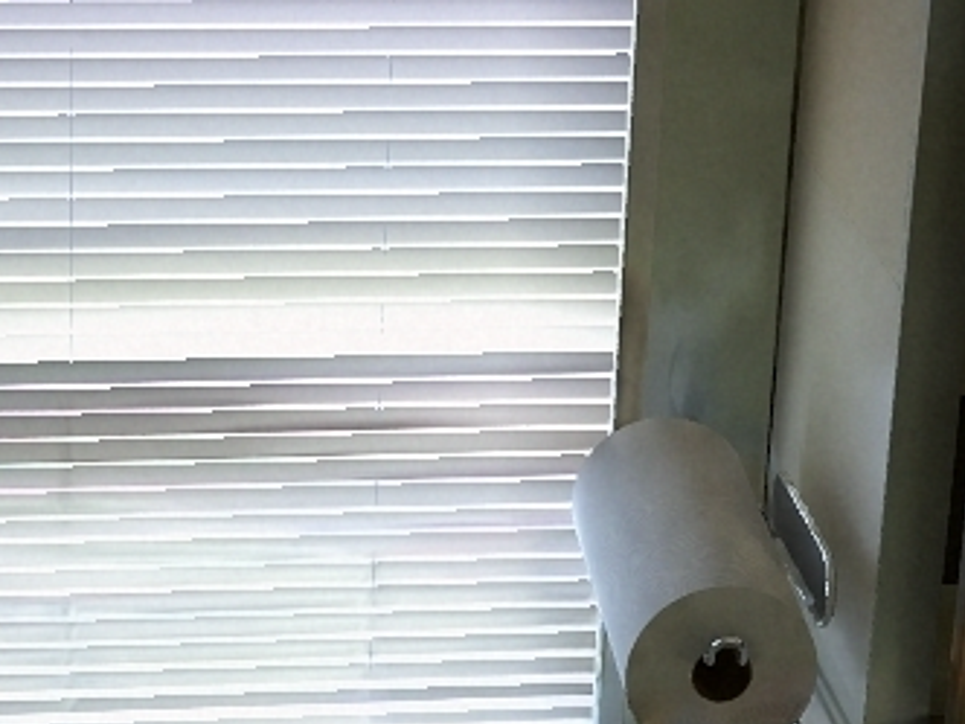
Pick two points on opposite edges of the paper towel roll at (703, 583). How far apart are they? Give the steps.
Physical span ≈ 13.2 cm
Edge pixels: (602, 618), (781, 558)
Apparent span = √((781 - 602)² + (618 - 558)²) = 189 px
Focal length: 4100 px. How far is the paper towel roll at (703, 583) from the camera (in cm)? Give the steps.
Distance from the camera = focal length × physical span / apparent span = 4100 × 13.2 / 189 = 286.3 cm
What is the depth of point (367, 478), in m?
3.084
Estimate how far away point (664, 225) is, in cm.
304.7
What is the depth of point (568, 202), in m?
3.022
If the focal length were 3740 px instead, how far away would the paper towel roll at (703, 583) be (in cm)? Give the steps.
Distance from the camera = focal length × physical span / apparent span = 3740 × 13.2 / 189 = 261.2 cm
